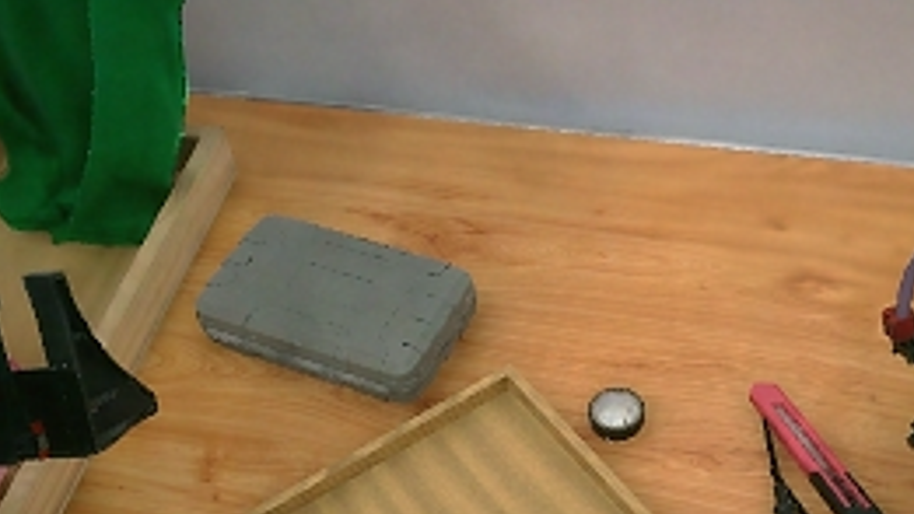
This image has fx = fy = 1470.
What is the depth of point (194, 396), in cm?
115.6
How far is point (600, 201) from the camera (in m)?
1.25
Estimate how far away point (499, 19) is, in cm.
128.2
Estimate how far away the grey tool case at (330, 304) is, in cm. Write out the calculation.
Actual size ≈ 20.3 cm
Edges: (217, 269), (454, 343)
Size in the image = √((454 - 217)² + (343 - 269)²) = 248 px
Distance = focal length · actual size / size in the image = 1470 · 20.3 / 248 = 120.3 cm
